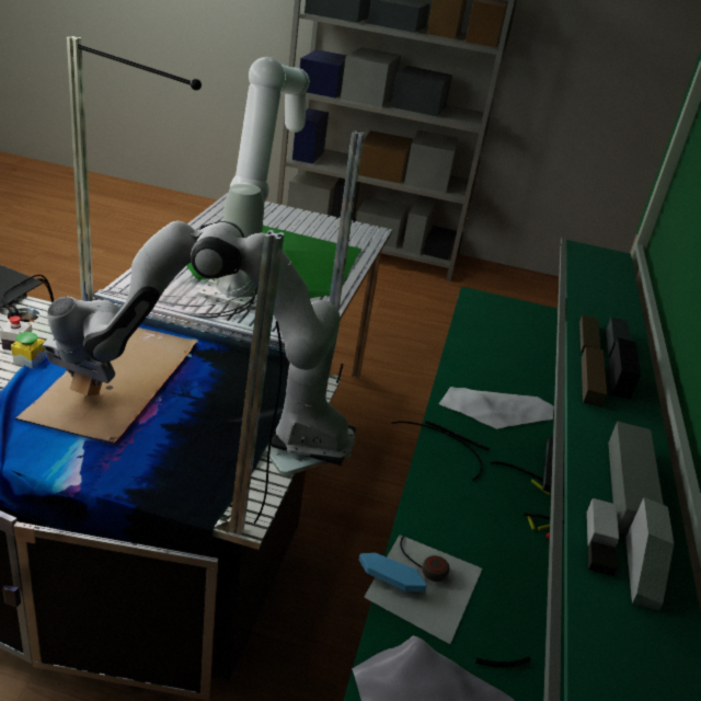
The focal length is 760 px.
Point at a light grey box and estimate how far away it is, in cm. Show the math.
Position in the image: (605, 512)
Opposite edges: (587, 523), (617, 523)
Size in pixels = 617 - 587 = 30 px
Physical size ~ 6.0 cm
Distance = focal length * physical size / size in pixels = 760 * 6.0 / 30 = 152.0 cm
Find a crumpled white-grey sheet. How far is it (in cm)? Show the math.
Position in the image: (525, 411)
Opposite edges: (439, 403), (552, 417)
Size in pixels = sqrt((552 - 439)**2 + (417 - 403)**2) = 114 px
Physical size ~ 37.1 cm
Distance = focal length * physical size / size in pixels = 760 * 37.1 / 114 = 247.3 cm
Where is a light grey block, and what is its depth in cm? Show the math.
Position in the image: (648, 575)
Opposite edges: (638, 604), (657, 502)
Size in pixels = sqrt((657 - 638)**2 + (604 - 502)**2) = 104 px
Physical size ~ 20.6 cm
Distance = focal length * physical size / size in pixels = 760 * 20.6 / 104 = 150.5 cm
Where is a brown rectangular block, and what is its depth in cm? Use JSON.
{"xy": [599, 391], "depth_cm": 196.7}
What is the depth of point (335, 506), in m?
3.057
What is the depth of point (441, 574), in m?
1.779
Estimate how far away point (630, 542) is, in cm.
153.1
